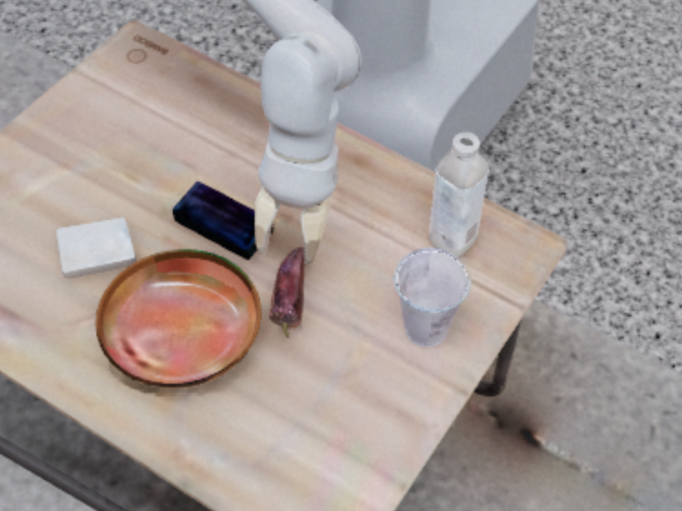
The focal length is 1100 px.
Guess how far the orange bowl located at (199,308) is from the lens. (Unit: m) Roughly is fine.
1.5m
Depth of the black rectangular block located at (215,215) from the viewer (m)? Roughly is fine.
1.6m
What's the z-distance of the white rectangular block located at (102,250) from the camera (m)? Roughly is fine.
1.5m
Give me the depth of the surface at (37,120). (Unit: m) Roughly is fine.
1.7m
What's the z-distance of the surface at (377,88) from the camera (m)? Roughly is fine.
2.0m
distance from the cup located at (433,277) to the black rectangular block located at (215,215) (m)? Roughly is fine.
0.3m
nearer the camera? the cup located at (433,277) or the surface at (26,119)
The cup located at (433,277)
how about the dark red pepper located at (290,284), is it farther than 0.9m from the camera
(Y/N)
Y
